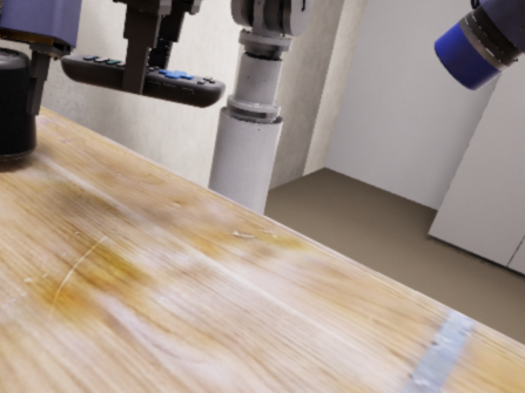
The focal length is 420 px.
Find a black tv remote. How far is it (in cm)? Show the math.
Pixel: (161, 86)
Opposite edges: (144, 79), (223, 96)
Size in the image = sqrt((223 - 144)^2 + (96 - 79)^2) = 81 px
Actual size: about 6.4 cm
Distance = focal length * actual size / size in the image = 420 * 6.4 / 81 = 33.2 cm
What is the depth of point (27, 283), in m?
0.31
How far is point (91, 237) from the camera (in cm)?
36.9
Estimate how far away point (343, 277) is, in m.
0.37
